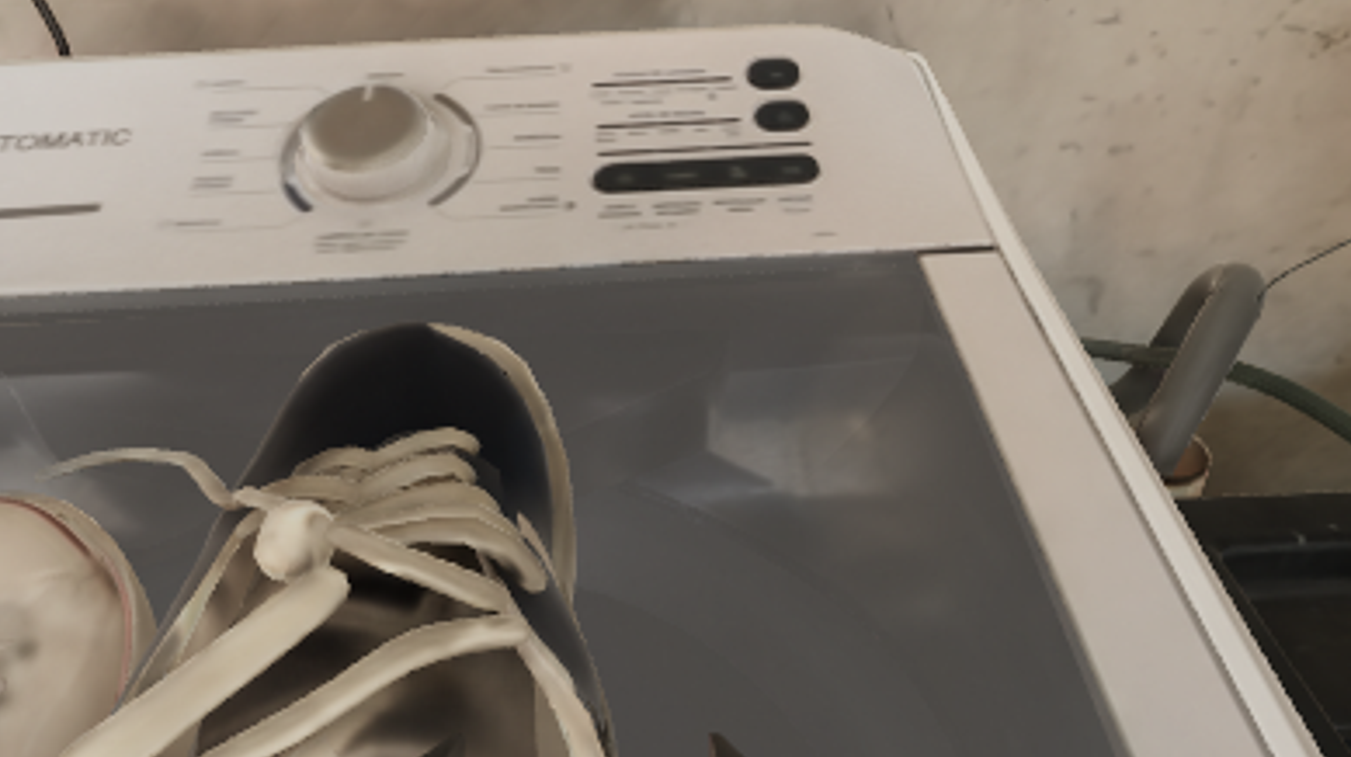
How far is the white washing machine @ (185, 123) from me, looking through this camera (inches)? Round it.

19 inches.

How far is the grey drain hose @ (1168, 404) from me, looking through this camera (inches)? Round it.

21 inches.

How far is the silver washer dial @ (394, 147) from me, looking through this camera (inches)? Round it.

18 inches.

Would you mind estimating how wide the silver washer dial @ (394, 147) is (inches)? Round it.

3 inches.

